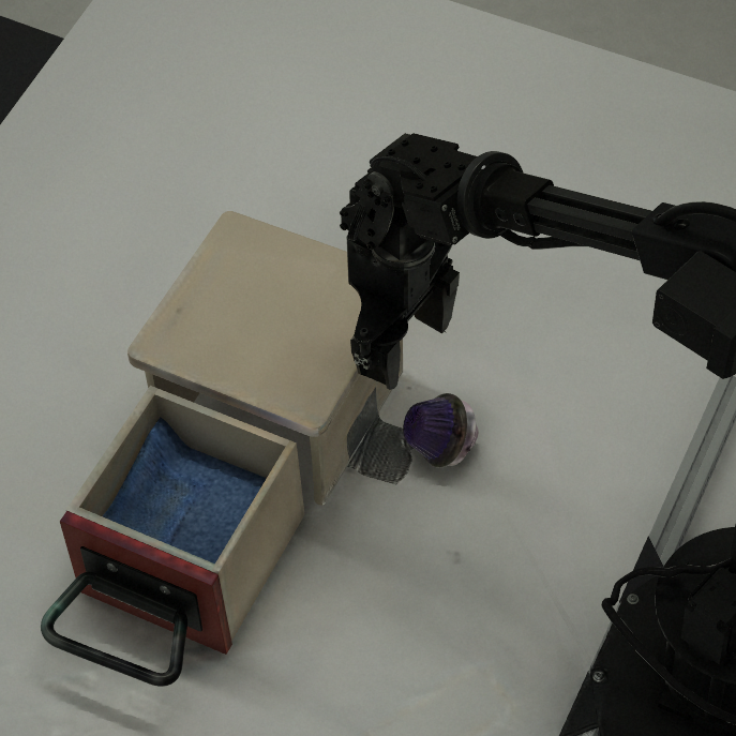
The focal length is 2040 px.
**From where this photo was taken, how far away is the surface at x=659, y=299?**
Roughly 1.0 m from the viewpoint.

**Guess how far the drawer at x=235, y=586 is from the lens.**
The drawer at x=235, y=586 sits about 1.3 m away.

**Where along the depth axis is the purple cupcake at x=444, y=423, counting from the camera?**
Around 1.4 m.

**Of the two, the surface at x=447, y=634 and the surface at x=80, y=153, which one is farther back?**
I'd go with the surface at x=80, y=153.

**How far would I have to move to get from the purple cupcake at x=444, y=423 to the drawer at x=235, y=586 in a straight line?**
0.2 m

